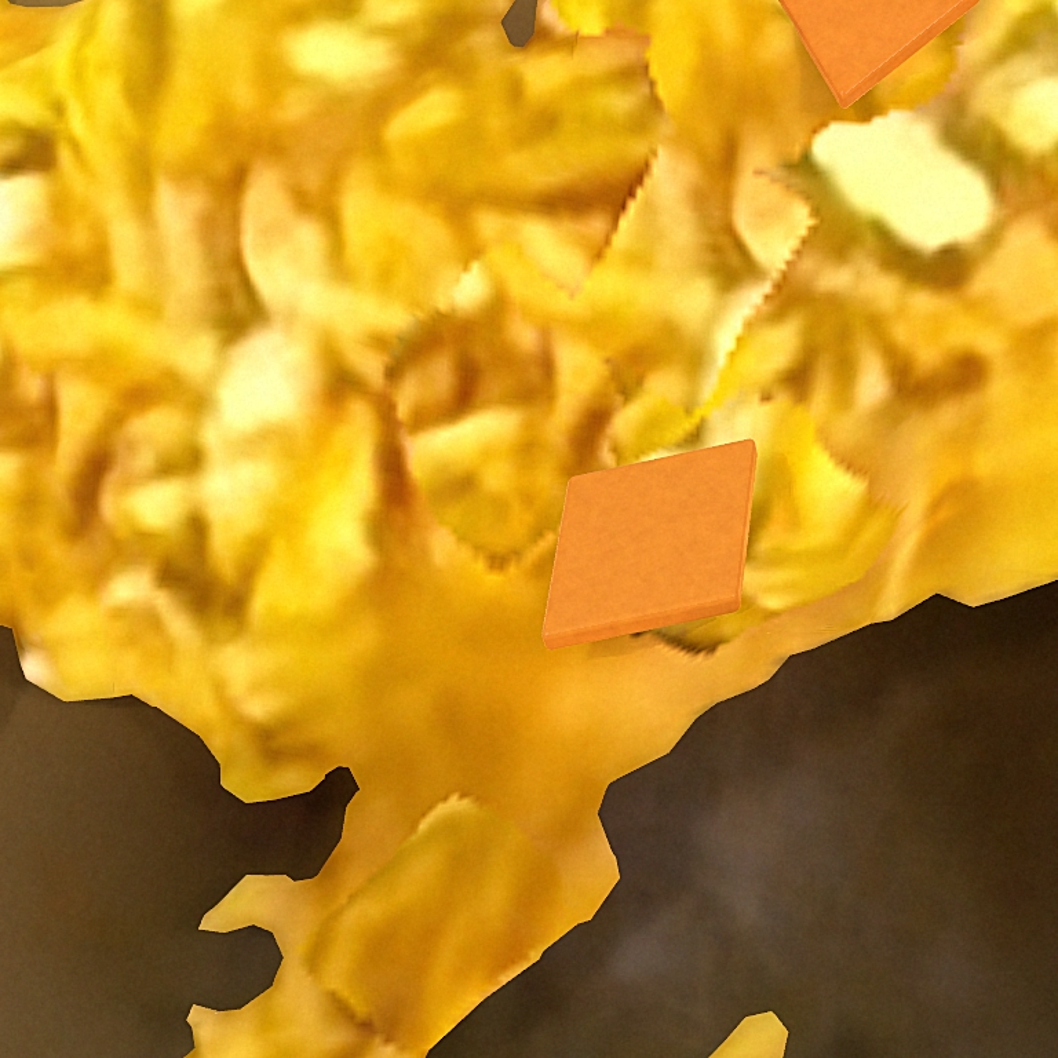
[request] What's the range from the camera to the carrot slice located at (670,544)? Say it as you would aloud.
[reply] Thirty-eight centimetres.
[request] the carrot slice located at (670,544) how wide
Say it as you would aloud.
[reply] Three centimetres.
